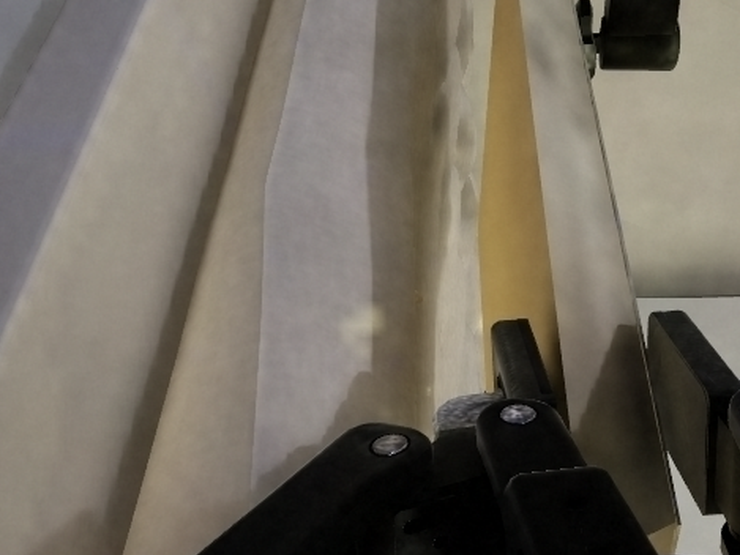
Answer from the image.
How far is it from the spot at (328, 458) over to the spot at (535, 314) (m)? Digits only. 0.084
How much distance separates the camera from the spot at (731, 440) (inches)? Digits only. 5.1
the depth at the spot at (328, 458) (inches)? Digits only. 4.7
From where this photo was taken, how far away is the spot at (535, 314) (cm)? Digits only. 19.2
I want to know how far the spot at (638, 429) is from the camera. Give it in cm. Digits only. 15.8
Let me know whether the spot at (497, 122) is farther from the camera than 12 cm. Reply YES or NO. YES
